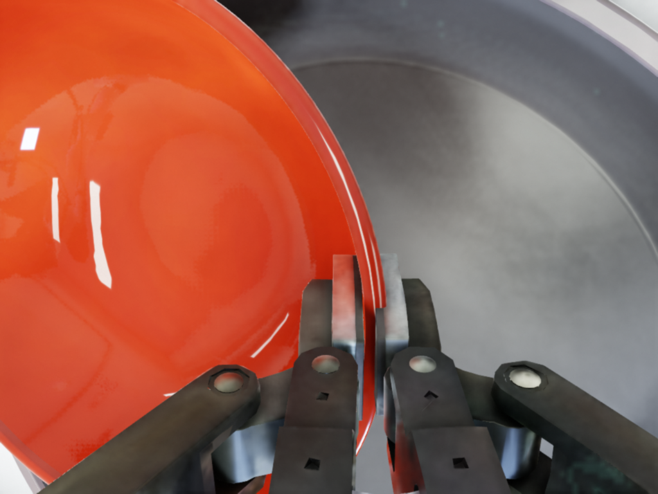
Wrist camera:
Taking depth into account, what's the distance between the surface at (200, 377) and the surface at (131, 471)? Roughly is fine.
2 cm
Estimate how far from the lens the surface at (464, 281) is. Roughly is fine.
26 cm
distance from camera to the surface at (244, 31)? Roughly is fine.
14 cm
